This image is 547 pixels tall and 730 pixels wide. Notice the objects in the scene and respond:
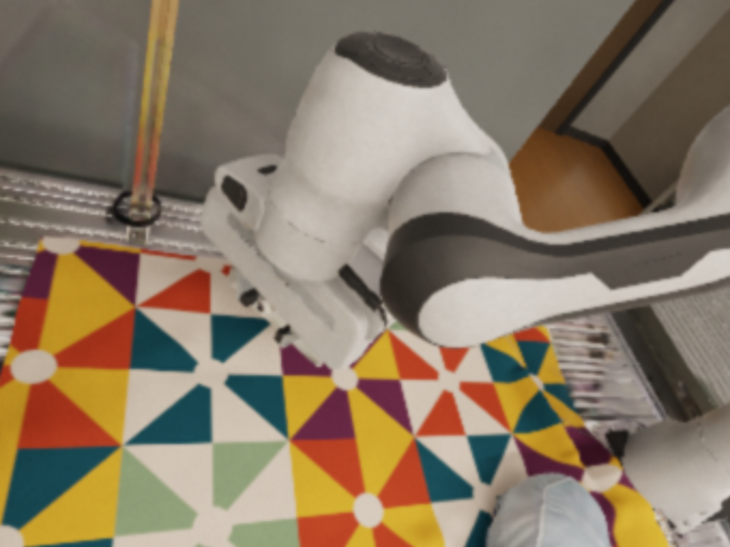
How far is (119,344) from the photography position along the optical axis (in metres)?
0.606

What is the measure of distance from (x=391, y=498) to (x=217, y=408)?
25.4 cm

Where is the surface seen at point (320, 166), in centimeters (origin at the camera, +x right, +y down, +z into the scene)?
(-2.8, -6.7, 32.7)

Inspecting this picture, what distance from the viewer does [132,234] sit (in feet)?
2.367

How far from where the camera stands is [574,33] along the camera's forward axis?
29.62 inches

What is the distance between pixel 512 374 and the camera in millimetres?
855

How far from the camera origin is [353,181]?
1.078ft

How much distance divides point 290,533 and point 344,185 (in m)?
0.421

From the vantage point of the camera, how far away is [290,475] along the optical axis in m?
0.583

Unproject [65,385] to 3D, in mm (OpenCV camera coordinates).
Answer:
(-336, 131, 550)

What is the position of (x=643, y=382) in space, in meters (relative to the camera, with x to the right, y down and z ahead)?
(0.618, 0.250, 1.034)

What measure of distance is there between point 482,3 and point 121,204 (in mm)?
593

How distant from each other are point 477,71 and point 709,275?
0.566 m

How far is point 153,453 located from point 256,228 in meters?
0.317

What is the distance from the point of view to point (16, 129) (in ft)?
2.305

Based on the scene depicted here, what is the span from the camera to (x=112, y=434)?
1.757ft

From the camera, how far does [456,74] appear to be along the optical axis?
0.766m
